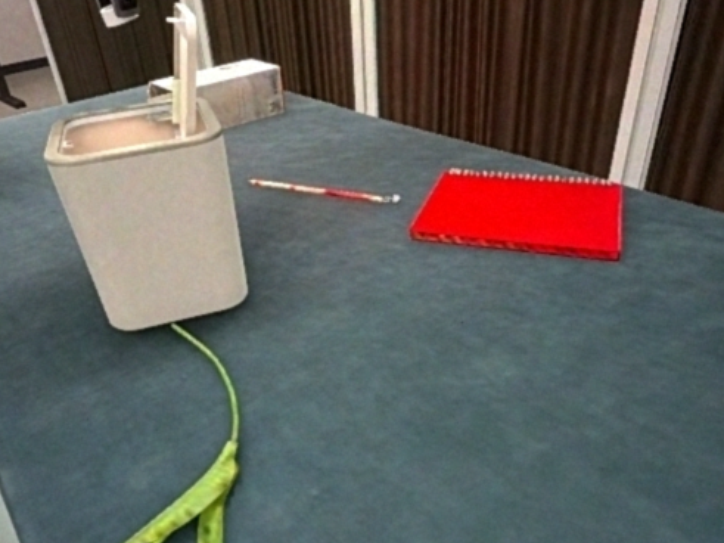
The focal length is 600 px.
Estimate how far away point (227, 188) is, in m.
0.505
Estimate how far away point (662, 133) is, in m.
0.777
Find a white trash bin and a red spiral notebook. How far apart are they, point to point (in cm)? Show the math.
White trash bin: pixel (120, 199), depth ≈ 47.0 cm
Red spiral notebook: pixel (584, 207), depth ≈ 65.0 cm
Offset in the image plane ≈ 43.6 cm
Depth offset = 65.0 − 47.0 = 18.0 cm
Distance = √(offset in the image plane² + depth offset²) = √(43.6² + 18.0²) = 47.2 cm
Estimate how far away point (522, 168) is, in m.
0.779
